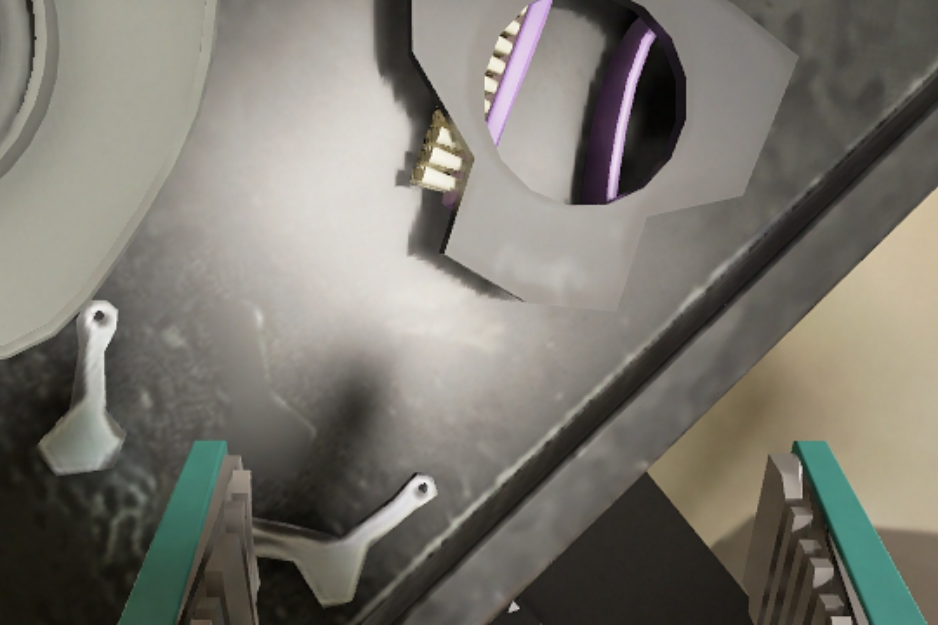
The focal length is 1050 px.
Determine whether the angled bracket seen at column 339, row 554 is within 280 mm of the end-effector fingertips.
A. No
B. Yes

B. Yes

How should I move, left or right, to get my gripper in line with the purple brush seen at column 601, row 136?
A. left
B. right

B. right

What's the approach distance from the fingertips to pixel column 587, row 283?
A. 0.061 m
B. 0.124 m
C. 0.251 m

B. 0.124 m

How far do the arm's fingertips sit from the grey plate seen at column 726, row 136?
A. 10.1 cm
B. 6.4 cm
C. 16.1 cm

C. 16.1 cm

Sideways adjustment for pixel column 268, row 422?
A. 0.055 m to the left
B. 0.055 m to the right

A. 0.055 m to the left

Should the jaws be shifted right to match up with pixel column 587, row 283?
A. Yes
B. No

A. Yes

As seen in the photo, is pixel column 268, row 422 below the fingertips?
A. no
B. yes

A. no

